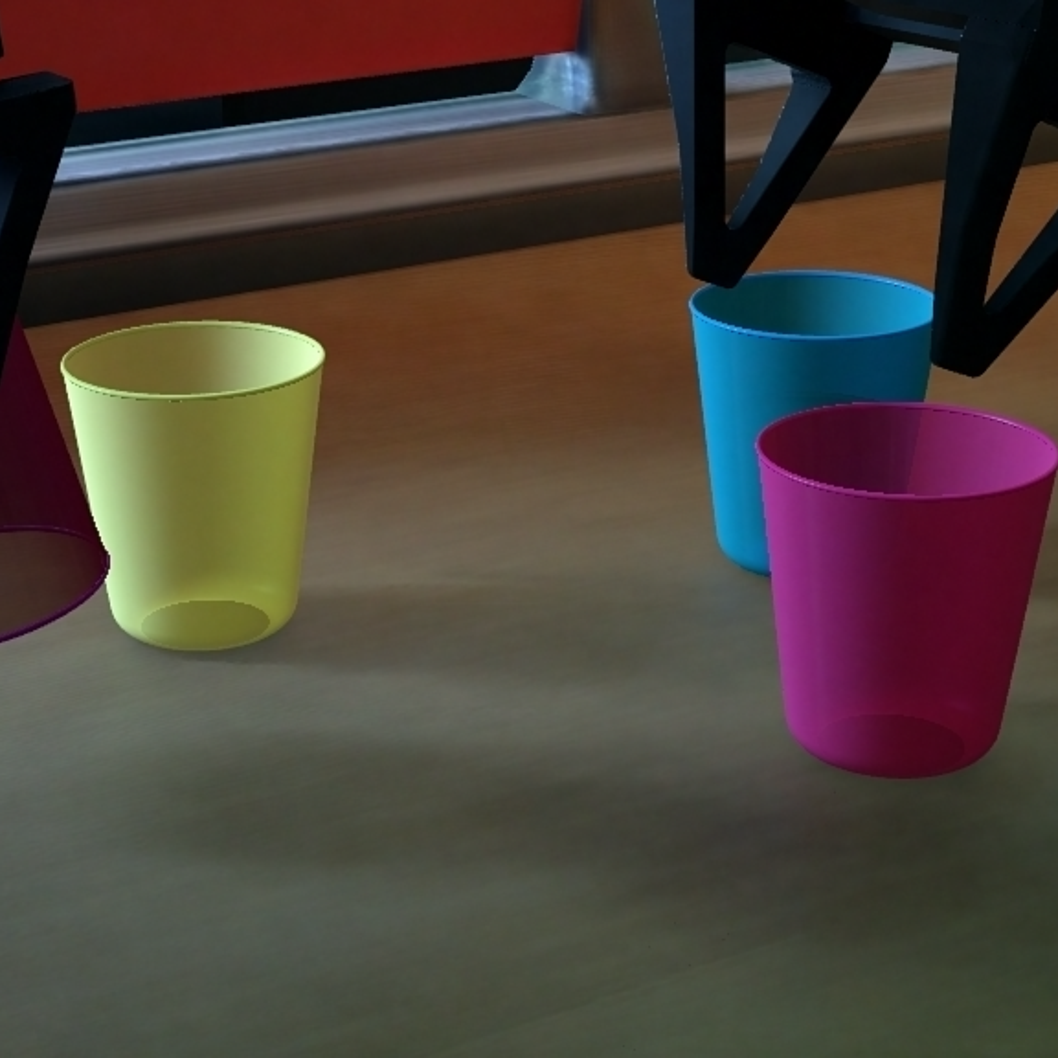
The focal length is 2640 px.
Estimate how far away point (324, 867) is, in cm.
64.7
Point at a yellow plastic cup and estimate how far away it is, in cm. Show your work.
Position in the image: (204, 548)
Edge pixels: (86, 485), (309, 485)
Span in the image = 309 - 86 = 223 px
True span ≈ 6.5 cm
Distance = focal length × true span / span in the image = 2640 × 6.5 / 223 = 77.0 cm
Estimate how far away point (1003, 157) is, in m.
0.575
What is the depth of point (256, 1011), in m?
0.584
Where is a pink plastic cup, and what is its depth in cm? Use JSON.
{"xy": [922, 667], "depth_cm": 66.4}
